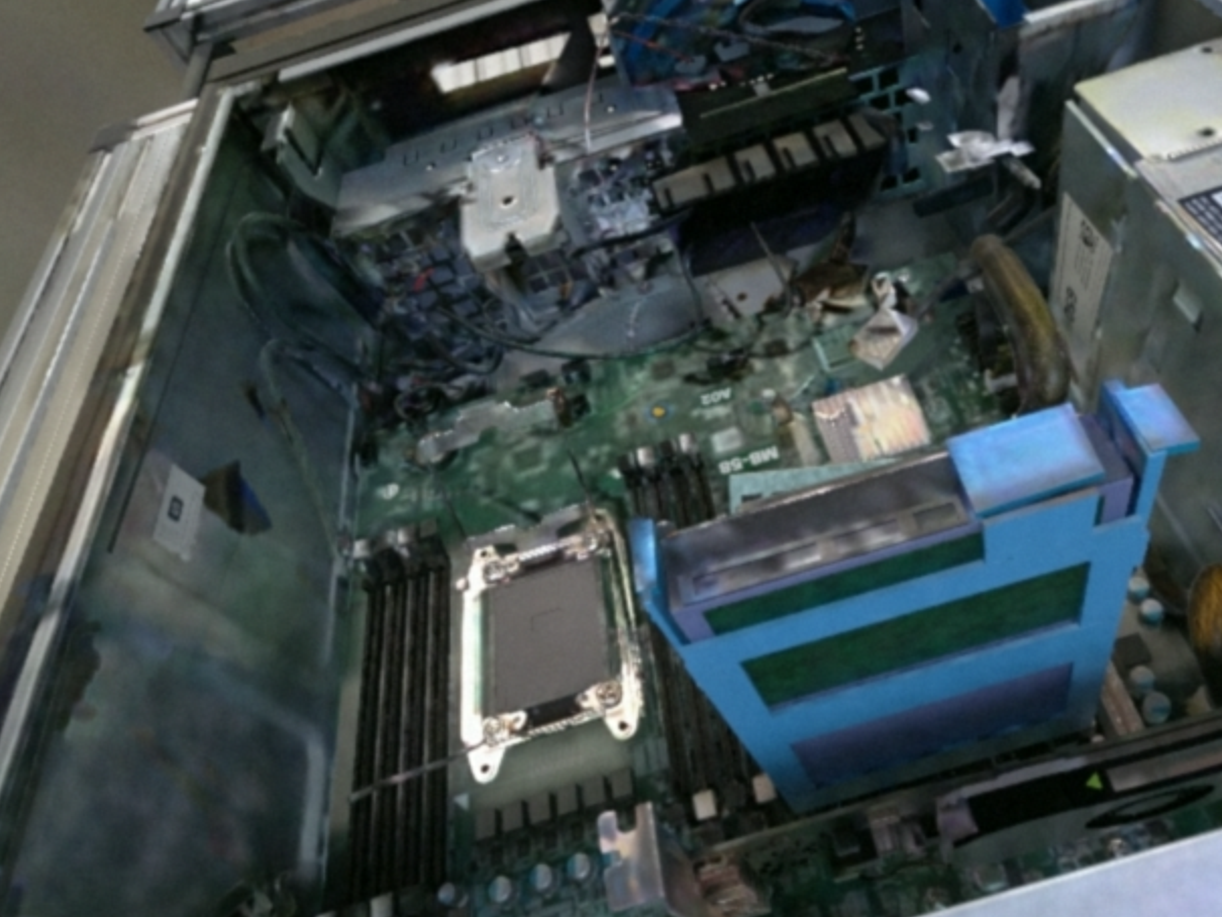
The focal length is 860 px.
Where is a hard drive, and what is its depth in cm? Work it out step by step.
Location: (784, 608)
Opposite edges: (689, 674), (1148, 538)
Size in the image = √((1148 - 689)² + (674 - 538)²) = 479 px
True size ≈ 10.5 cm
Distance from the camera = focal length × true size / size in the image = 860 × 10.5 / 479 = 18.9 cm
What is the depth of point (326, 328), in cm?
46.6
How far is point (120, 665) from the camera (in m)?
0.268
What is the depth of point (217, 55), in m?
0.959
